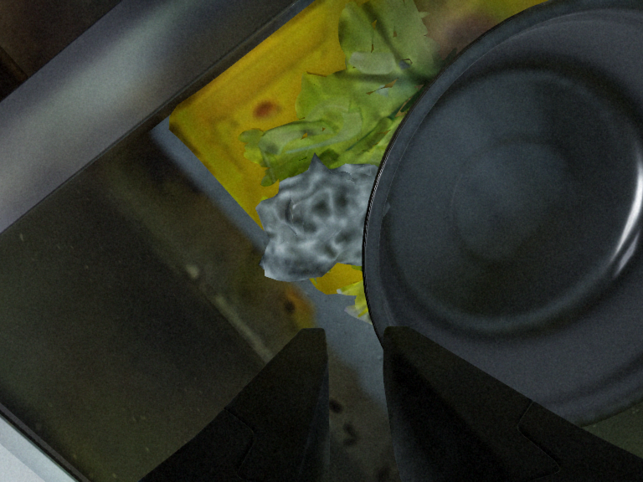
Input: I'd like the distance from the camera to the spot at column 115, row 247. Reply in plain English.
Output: I'd say 327 millimetres.
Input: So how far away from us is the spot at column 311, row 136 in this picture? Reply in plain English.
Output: I'd estimate 367 millimetres.
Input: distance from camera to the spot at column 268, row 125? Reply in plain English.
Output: Depth: 365 millimetres.
